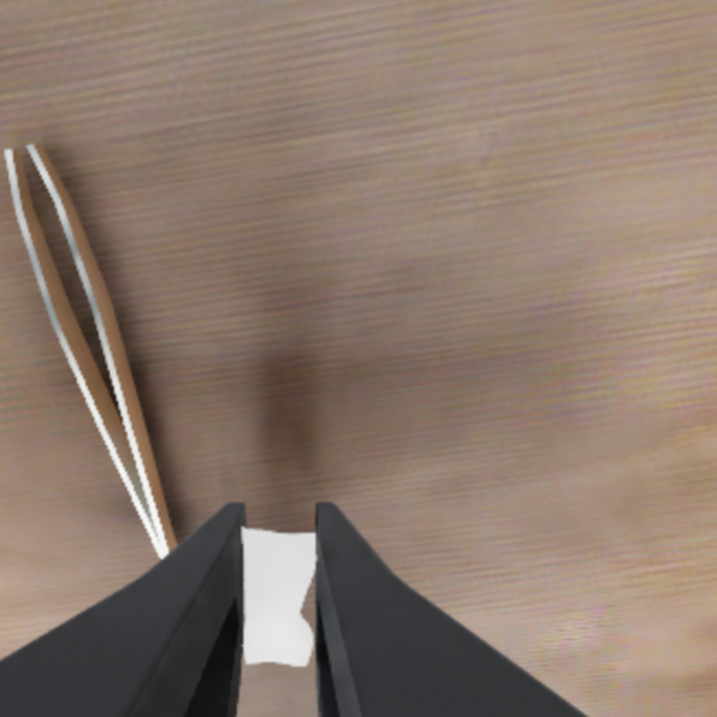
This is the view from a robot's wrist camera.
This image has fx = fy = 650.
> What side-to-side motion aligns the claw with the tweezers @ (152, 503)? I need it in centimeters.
2.2 centimeters left
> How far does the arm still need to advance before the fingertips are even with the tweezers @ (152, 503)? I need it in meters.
Approx. 0.007 meters
